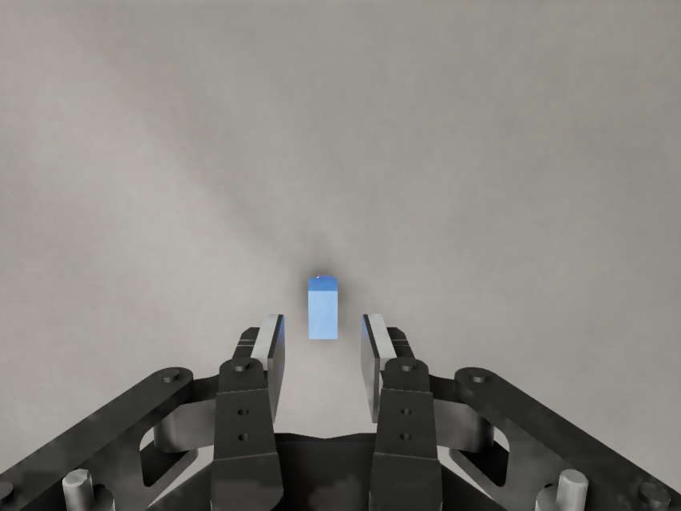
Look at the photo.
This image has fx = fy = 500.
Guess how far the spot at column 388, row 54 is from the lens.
It's about 20.3 centimetres away.

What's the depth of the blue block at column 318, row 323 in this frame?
It's roughly 20.5 centimetres from the lens.

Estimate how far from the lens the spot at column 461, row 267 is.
22.9 centimetres from the camera.

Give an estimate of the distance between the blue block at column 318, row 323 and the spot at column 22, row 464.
It's about 12.1 centimetres.

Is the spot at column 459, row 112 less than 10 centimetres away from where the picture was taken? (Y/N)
N.

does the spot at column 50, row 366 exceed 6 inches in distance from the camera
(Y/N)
Y.

